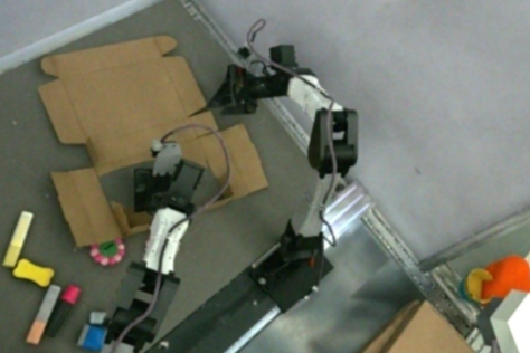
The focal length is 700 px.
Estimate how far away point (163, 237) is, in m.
1.295
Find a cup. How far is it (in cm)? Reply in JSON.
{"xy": [470, 291], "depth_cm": 192.7}
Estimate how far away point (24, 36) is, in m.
1.629
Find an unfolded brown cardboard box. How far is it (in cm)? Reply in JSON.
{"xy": [144, 95], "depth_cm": 174.9}
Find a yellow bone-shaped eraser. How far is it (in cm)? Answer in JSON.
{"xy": [29, 273], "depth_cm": 144.6}
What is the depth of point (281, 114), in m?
1.966
